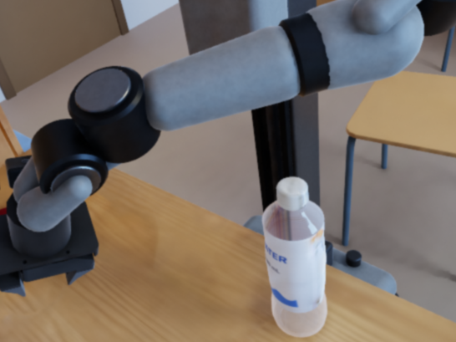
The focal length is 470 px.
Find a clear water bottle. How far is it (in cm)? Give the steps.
Pixel: (304, 299)
Opposite edges: (268, 270), (325, 266)
Size in the image = sqrt((325 - 268)**2 + (270 - 266)**2) = 57 px
Physical size ~ 5.8 cm
Distance = focal length * physical size / size in the image = 470 * 5.8 / 57 = 47.8 cm
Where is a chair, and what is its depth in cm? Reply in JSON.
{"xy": [413, 108], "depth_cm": 134.9}
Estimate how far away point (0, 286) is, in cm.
45.4
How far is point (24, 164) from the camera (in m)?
0.509
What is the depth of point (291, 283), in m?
0.477
